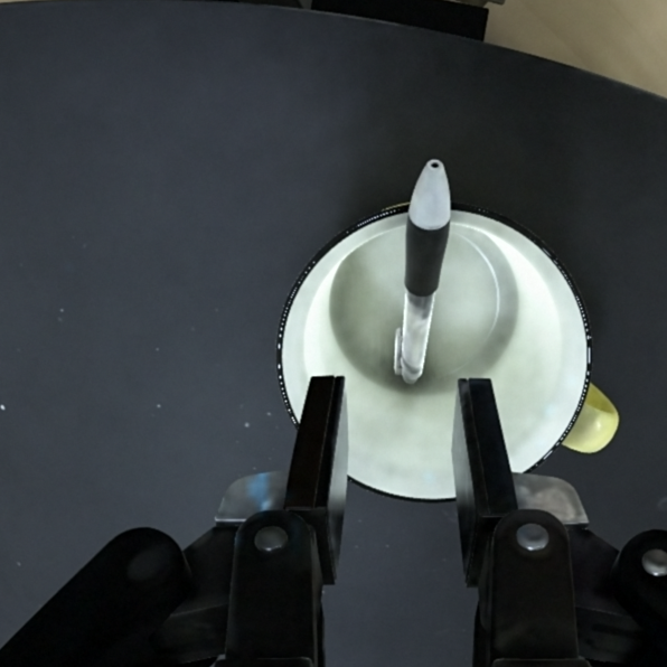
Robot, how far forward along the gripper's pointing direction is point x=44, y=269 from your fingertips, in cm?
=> Counting only the direction the gripper points, point x=44, y=269 is ahead of the jaw tips by 12.8 cm.
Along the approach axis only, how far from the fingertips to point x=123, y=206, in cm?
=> Projected onto the approach axis, the distance from the fingertips to point x=123, y=206 comes to 13.6 cm.
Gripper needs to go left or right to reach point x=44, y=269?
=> Horizontally, point x=44, y=269 is offset from the gripper to the left.
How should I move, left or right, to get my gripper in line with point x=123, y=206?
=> Aligning the TCP with point x=123, y=206 requires a shift to the left.
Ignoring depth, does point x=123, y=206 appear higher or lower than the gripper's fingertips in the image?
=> In the image, point x=123, y=206 appears higher than the gripper's fingertips.
